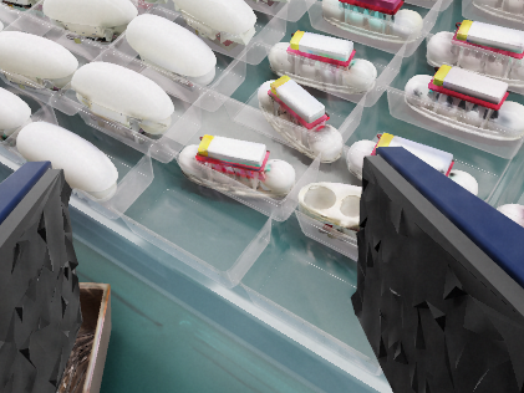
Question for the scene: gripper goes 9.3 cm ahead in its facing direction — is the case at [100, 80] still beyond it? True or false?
True.
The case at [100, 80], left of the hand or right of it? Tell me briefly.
Left for the case at [100, 80].
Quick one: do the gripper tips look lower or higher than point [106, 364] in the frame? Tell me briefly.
The gripper tips are higher in the frame.
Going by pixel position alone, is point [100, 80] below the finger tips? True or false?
False.
